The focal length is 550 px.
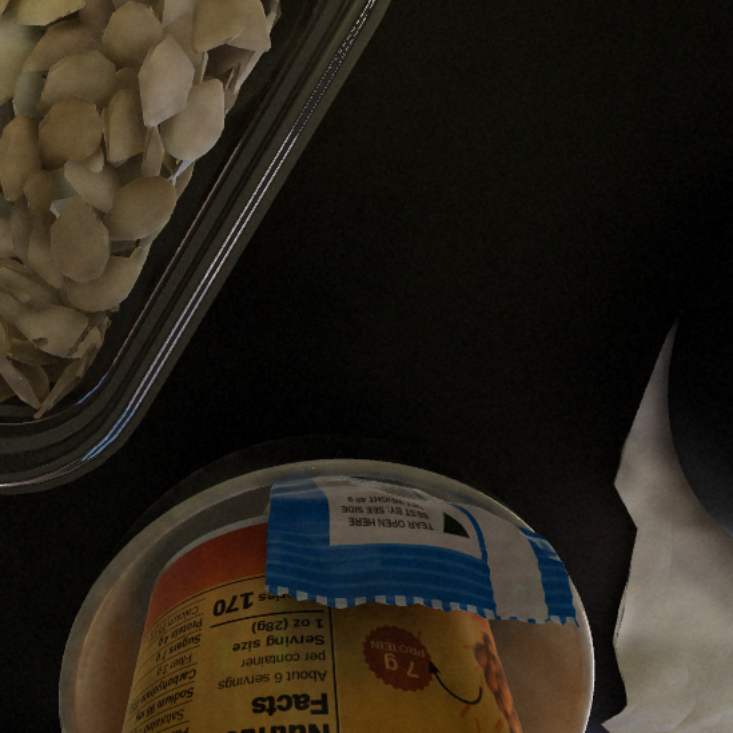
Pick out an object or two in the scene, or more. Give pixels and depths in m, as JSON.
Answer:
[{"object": "snack wrapper", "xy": [317, 520], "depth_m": 0.089}, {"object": "pumpkin seed", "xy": [78, 293], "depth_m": 0.104}]

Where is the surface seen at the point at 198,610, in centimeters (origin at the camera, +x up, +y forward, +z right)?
(-4.8, 10.3, -3.4)

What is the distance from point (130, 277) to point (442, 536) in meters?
0.076

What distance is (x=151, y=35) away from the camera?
0.096 metres

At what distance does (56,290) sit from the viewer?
0.345ft

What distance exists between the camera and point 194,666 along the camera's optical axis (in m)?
0.093

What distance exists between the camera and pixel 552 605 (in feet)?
0.310

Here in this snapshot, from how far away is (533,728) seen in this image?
14.2 centimetres

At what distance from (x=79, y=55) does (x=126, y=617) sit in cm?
12.7

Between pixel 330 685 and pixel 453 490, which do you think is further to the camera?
pixel 453 490

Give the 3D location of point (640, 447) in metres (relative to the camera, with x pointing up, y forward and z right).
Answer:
(-0.027, 0.197, 0.084)

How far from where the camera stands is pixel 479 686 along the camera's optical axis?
0.102m

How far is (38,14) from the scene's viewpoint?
9.2cm

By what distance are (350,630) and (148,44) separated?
0.364 feet

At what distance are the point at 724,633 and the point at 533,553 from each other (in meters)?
0.164

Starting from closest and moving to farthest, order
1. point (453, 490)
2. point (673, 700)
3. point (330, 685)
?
point (330, 685) → point (453, 490) → point (673, 700)

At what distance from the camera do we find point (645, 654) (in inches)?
8.24
